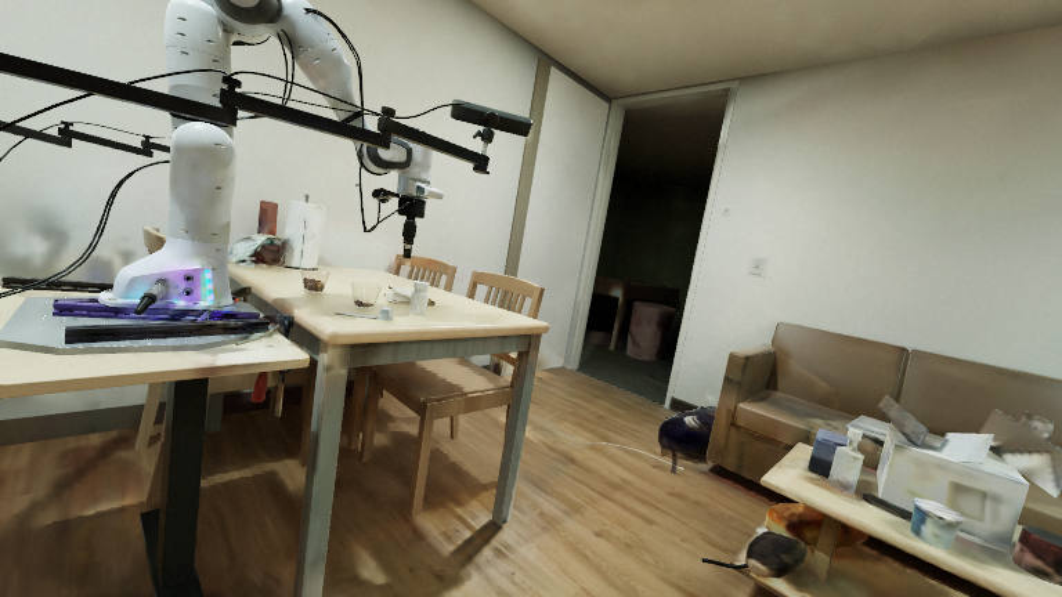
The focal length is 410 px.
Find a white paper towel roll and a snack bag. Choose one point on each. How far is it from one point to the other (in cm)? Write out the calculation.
White paper towel roll: pixel (314, 219), depth ≈ 179.2 cm
Snack bag: pixel (255, 245), depth ≈ 166.4 cm
Difference in the image plane ≈ 21.6 cm
Depth difference = 179.2 − 166.4 = 12.8 cm
Straight-line distance = √(difference in the image plane² + depth difference²) = √(21.6² + 12.8²) = 25.1 cm
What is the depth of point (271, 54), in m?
1.85
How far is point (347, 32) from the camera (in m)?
2.05
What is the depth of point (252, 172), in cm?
188.9
